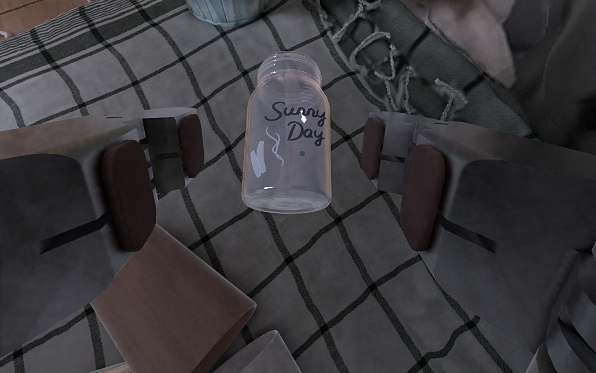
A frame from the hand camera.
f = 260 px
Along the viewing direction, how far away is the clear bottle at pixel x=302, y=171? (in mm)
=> ~173 millimeters.
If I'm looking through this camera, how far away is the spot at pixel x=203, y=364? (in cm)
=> ~18.6 centimeters.
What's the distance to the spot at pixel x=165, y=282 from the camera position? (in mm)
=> ~152 millimeters.
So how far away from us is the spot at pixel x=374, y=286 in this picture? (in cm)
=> ~21.6 centimeters.
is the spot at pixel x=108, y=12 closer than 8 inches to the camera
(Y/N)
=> N.
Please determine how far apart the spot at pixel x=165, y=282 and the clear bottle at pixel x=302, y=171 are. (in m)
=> ~0.108 meters.
